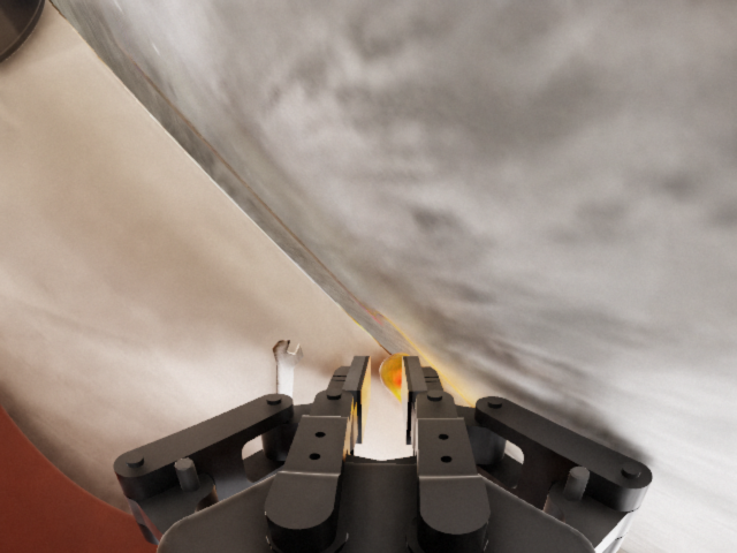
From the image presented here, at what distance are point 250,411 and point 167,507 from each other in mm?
40

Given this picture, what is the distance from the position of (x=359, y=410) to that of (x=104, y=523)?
0.108 meters

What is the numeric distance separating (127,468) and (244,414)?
3.9cm

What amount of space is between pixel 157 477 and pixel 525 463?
0.093 meters

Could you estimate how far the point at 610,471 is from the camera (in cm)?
6.1

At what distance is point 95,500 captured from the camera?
0.091 meters

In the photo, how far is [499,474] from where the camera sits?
9.3 cm

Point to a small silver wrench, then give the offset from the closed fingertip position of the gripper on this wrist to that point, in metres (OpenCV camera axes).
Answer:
(287, 376), offset (-0.041, -0.003, -0.002)

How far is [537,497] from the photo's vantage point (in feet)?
0.253

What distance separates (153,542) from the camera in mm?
63

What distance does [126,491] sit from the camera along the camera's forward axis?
6.1cm

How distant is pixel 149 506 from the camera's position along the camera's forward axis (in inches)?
2.39

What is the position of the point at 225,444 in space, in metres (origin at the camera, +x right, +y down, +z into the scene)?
(-0.038, 0.044, 0.083)

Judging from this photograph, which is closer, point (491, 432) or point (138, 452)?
point (138, 452)

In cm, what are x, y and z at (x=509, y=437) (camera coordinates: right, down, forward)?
(3.9, 4.4, 8.7)

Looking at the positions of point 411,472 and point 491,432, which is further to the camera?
point 491,432

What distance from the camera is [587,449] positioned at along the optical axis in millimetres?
71
